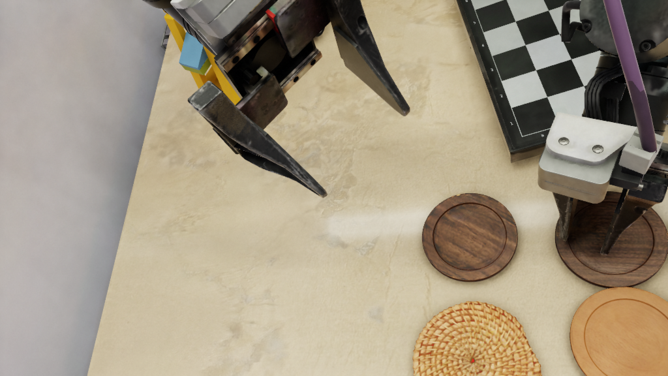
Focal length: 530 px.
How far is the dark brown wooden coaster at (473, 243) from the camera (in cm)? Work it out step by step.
Real span: about 9.0 cm
Opposite edges: (422, 237), (517, 237)
Span in pixels = 517 - 422 = 95 px
Distance = focal length * real span / span in pixels = 530 * 9.0 / 95 = 50.2 cm
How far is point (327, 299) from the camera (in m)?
0.544
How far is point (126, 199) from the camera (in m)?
0.738
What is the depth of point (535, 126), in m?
0.527
